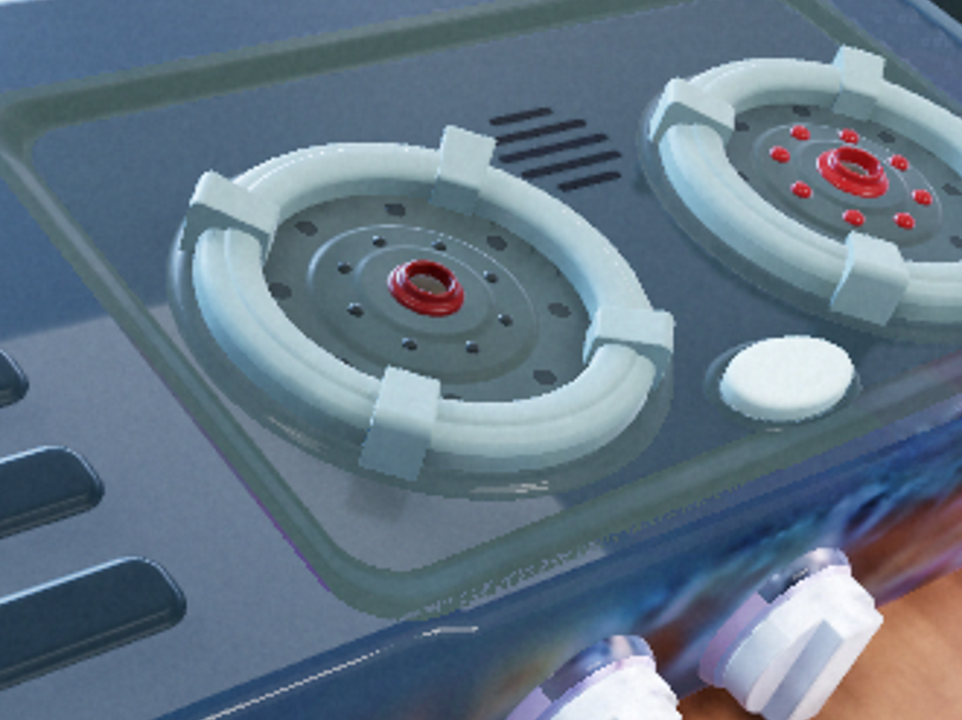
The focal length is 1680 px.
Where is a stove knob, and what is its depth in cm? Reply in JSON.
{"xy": [829, 642], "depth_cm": 27.8}
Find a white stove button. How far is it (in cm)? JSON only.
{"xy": [808, 386], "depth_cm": 29.5}
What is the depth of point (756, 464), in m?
0.281
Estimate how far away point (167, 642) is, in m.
0.228
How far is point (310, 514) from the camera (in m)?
0.254
